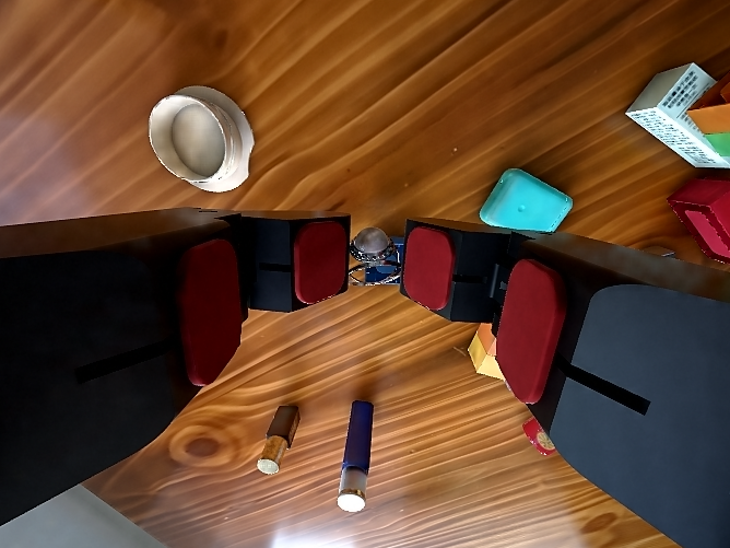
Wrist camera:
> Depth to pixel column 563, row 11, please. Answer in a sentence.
Pixel column 563, row 11 lies at roughly 17.6 centimetres from the camera.
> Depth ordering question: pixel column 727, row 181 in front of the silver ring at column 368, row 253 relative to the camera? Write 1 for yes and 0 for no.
0
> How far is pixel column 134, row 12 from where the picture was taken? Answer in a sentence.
Pixel column 134, row 12 lies at roughly 19.6 centimetres from the camera.
